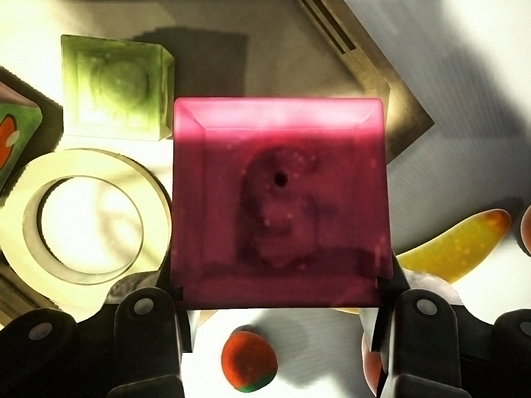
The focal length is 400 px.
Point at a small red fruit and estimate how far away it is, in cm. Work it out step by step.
Pixel: (253, 369)
Endpoints: (226, 341), (269, 383)
Span in the image = √((269 − 226)² + (383 − 341)²) = 60 px
Real span ≈ 4.4 cm
Depth = focal length × real span ÷ span in the image = 400 × 4.4 ÷ 60 = 29.3 cm
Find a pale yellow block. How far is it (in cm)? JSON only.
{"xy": [133, 77], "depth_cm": 22.4}
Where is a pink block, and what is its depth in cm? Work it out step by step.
Pixel: (301, 223)
Endpoints: (172, 204), (388, 204)
Span in the image = 388 − 172 = 216 px
Real span ≈ 5.2 cm
Depth = focal length × real span ÷ span in the image = 400 × 5.2 ÷ 216 = 9.6 cm
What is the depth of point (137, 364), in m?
0.071
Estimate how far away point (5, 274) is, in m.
0.287
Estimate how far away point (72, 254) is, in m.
0.297
